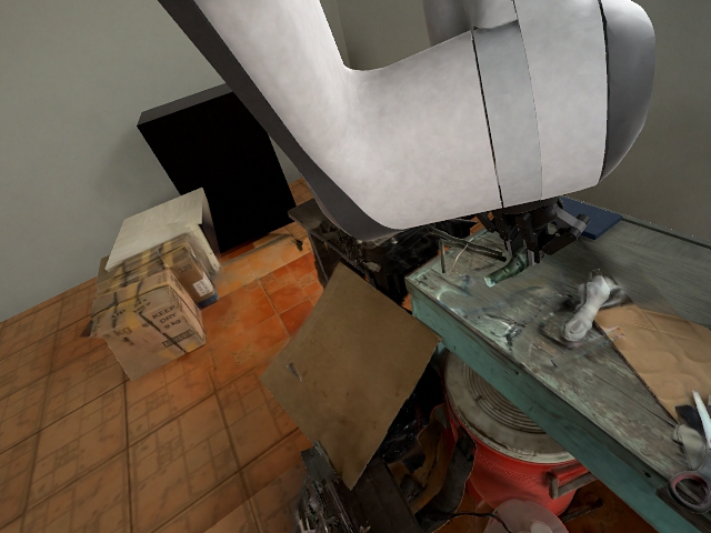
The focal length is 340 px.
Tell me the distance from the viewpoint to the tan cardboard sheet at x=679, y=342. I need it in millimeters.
532 millimetres.
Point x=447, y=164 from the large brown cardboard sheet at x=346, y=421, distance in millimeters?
832 millimetres.
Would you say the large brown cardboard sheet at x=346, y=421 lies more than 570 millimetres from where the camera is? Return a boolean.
True
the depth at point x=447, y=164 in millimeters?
167 millimetres.
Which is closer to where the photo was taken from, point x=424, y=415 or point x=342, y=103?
Point x=342, y=103.
